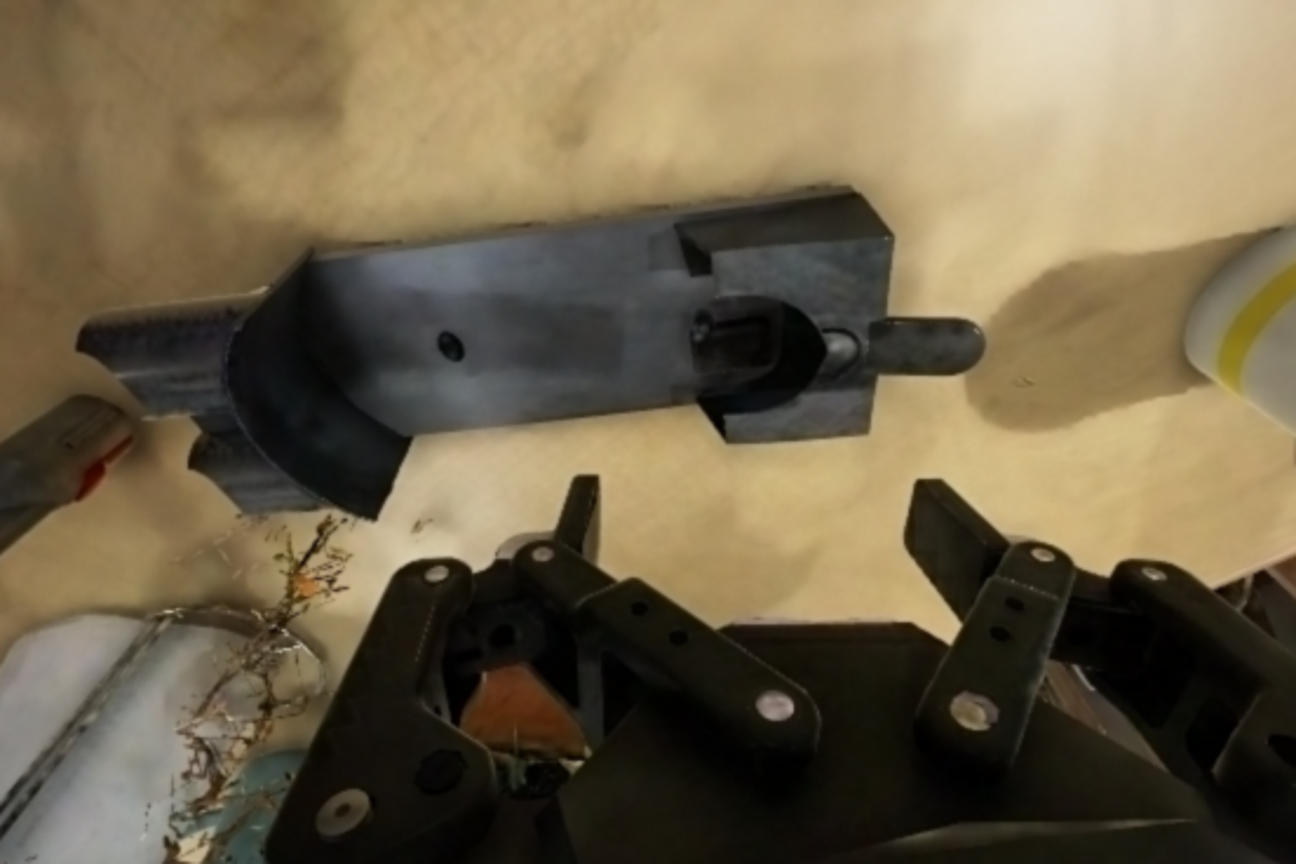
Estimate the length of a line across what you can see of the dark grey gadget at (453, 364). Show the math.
Real span ≈ 29.3 cm
Edge pixels: (145, 420), (889, 287)
Span in pixels = sqrt((889 - 145)^2 + (420 - 287)^2) = 756 px
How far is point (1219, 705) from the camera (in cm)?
9.7
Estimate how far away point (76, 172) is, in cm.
23.7
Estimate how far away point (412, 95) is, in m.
0.224
